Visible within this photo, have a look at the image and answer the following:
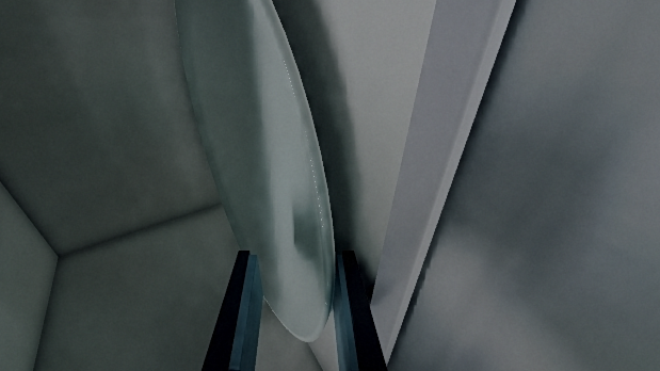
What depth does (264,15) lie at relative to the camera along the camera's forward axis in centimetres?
7.6

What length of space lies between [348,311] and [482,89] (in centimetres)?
7.6

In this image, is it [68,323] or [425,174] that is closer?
[425,174]

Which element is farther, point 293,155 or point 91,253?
point 91,253

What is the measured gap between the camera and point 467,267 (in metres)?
0.12

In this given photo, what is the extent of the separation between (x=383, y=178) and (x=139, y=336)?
0.25m

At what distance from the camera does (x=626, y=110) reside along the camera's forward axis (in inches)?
2.89

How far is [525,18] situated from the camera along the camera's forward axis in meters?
0.08

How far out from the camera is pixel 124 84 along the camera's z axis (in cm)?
23.2

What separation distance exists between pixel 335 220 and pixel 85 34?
256 millimetres

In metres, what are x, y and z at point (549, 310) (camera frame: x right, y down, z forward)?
(0.073, 0.042, 0.103)

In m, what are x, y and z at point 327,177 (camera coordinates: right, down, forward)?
(-0.002, -0.003, 0.114)

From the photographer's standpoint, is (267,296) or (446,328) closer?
(446,328)

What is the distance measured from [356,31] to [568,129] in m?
0.06

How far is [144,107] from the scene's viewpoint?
25.0 cm

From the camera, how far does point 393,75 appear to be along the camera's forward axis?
0.07 metres

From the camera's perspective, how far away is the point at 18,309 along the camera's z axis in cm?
19.0
